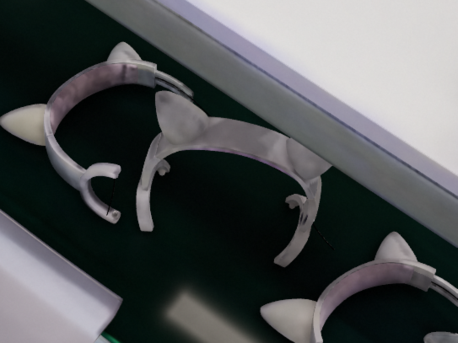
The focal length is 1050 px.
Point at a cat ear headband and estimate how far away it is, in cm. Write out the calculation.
Location: (298, 320)
Edges: (260, 313), (432, 267)
Apparent size = √((432 - 260)² + (313 - 267)²) = 178 px
Real size ≈ 15.9 cm
Depth = focal length · real size / apparent size = 1050 · 15.9 / 178 = 93.8 cm
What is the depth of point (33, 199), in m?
0.947
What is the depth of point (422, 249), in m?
0.979
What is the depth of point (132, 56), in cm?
101.8
